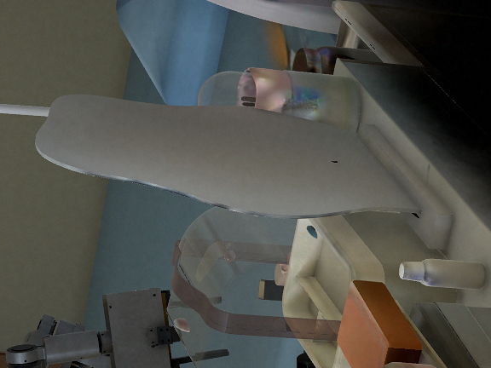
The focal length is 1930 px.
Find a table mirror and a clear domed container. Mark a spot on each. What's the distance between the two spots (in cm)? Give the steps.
Table mirror: pixel (210, 154), depth ≈ 264.3 cm
Clear domed container: pixel (239, 87), depth ≈ 288.1 cm
Offset in the image plane ≈ 11.6 cm
Depth offset = 288.1 - 264.3 = 23.8 cm
Total distance = √(offset in the image plane² + depth offset²) = √(11.6² + 23.8²) = 26.5 cm
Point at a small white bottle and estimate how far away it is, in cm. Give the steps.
Location: (473, 274)
Opposite edges: (424, 272), (486, 276)
Span in the image = √((486 - 424)² + (276 - 272)²) = 62 px
Physical span ≈ 8.2 cm
Distance = focal length · physical span / span in the image = 1930 · 8.2 / 62 = 255.3 cm
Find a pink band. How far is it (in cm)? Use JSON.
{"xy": [278, 82], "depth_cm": 289.4}
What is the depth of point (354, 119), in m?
2.92
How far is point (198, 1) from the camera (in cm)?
428.4
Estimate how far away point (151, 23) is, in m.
4.55
